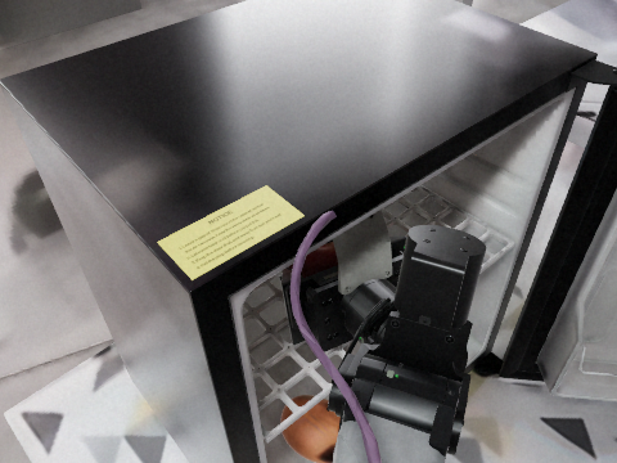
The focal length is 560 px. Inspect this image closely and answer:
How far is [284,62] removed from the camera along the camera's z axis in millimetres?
496

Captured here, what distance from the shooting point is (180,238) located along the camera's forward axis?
0.335 m

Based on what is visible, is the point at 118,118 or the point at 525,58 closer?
the point at 118,118

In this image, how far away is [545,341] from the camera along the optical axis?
72.5 cm

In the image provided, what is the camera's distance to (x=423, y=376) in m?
0.360

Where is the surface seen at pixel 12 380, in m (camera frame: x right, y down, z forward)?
(-0.906, 0.455, 1.723)

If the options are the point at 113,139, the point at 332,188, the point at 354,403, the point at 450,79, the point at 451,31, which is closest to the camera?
the point at 354,403

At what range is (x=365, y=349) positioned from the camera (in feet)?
1.316

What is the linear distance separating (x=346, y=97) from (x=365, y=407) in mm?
244

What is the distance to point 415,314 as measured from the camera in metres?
0.380

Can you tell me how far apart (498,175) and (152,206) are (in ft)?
1.322

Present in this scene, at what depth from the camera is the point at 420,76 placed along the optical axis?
0.474m

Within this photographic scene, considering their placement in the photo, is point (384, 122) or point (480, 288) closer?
point (384, 122)

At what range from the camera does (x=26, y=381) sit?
1.719 meters

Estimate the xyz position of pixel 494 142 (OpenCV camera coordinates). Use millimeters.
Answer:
(199, -96, 593)

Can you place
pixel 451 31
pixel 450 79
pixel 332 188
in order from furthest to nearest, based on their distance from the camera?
pixel 451 31, pixel 450 79, pixel 332 188

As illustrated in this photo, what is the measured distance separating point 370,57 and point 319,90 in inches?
2.95

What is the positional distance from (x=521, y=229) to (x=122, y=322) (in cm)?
44.5

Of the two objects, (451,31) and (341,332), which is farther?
(451,31)

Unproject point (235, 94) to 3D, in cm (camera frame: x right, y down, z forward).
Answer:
(-5.9, -11.2, 45.7)

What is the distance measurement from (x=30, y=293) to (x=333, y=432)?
1.668m

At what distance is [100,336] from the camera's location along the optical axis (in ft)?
6.014

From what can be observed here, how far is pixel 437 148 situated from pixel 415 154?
20mm
